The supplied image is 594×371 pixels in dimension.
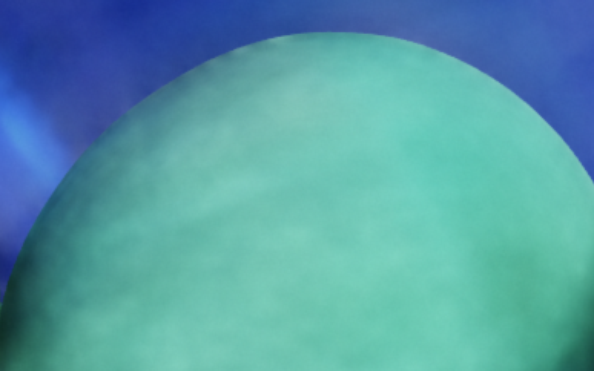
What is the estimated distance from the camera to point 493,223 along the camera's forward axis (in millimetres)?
83

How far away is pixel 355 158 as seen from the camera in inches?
3.27

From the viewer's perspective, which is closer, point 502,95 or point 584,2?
point 502,95

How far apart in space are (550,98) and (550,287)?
47mm

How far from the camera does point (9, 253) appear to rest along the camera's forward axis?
0.469 feet

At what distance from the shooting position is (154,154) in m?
0.09

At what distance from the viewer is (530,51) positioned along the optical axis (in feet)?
0.41

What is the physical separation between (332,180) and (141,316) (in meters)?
0.02

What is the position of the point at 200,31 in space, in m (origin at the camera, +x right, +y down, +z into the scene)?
(-0.012, -0.020, 0.128)

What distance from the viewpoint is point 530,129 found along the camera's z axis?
93 millimetres

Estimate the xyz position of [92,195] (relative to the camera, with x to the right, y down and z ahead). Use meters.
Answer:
(-0.018, 0.001, 0.091)

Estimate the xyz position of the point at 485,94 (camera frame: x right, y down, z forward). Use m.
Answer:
(0.018, -0.009, 0.094)

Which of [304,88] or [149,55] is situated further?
[149,55]

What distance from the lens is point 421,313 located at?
0.263 feet

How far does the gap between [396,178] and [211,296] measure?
1.8 cm

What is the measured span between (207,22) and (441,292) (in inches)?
2.37

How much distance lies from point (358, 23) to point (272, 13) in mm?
11

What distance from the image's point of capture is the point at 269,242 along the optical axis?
0.08 meters

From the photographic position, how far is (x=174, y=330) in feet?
0.26

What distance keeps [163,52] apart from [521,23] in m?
0.04
